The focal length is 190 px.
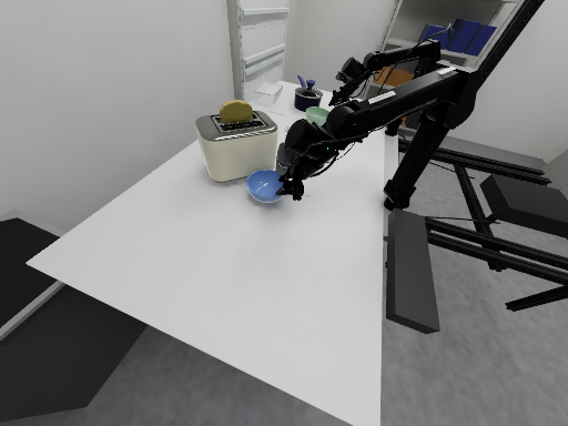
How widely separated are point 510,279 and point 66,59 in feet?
9.17

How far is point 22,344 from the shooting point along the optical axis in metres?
0.52

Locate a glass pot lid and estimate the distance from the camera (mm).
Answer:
(307, 92), 1092 mm

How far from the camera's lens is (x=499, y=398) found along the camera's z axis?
37.85 inches

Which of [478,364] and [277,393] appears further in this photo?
[478,364]

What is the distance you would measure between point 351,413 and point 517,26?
1.00 metres

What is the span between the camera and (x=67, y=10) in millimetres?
684

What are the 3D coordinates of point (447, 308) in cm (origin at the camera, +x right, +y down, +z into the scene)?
(104.4, 61.2, 122.7)

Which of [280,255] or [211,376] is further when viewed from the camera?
[211,376]

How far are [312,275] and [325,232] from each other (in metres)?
0.15

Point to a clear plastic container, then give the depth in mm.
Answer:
(266,90), 1144 mm

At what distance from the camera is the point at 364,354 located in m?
0.39

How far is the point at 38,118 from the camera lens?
2.309 ft

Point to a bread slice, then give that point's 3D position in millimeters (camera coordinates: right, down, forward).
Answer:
[239, 112], at (-139, -311, 597)

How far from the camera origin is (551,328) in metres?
1.21

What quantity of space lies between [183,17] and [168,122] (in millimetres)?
576

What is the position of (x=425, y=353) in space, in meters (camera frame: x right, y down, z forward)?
(0.777, 0.771, 1.056)

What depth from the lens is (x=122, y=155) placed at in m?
1.03

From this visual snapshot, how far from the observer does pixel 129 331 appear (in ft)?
2.93

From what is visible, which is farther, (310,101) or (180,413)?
(310,101)
